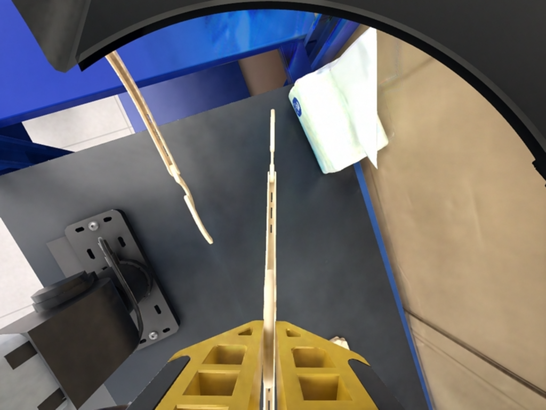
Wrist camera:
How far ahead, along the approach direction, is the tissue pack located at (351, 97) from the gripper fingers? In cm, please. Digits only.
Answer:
19.3
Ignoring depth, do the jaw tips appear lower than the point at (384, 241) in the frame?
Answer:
yes
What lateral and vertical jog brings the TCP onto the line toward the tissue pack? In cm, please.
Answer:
10.0 to the right / 15.0 up
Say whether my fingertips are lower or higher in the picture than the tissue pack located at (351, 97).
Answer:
lower
